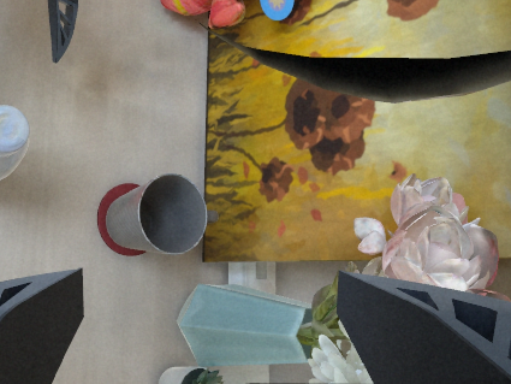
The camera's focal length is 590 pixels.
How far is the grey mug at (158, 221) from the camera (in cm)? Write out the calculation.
True size ≈ 11.7 cm
Edge pixels: (117, 244), (203, 197)
Apparent size = √((203 − 117)² + (244 − 197)²) = 98 px
Depth = focal length × true size / apparent size = 590 × 11.7 / 98 = 70.4 cm
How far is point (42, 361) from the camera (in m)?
0.106
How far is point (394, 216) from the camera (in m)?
0.481
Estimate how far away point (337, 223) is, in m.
0.628
